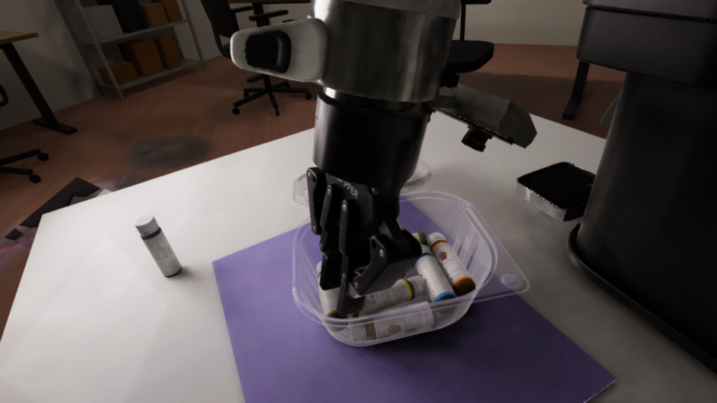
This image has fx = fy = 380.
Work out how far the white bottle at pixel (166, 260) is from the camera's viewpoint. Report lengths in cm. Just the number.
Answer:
43.4
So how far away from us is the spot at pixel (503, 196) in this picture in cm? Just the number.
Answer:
50.1
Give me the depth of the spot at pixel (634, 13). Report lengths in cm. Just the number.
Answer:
26.2
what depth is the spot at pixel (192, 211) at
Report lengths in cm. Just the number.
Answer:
56.4
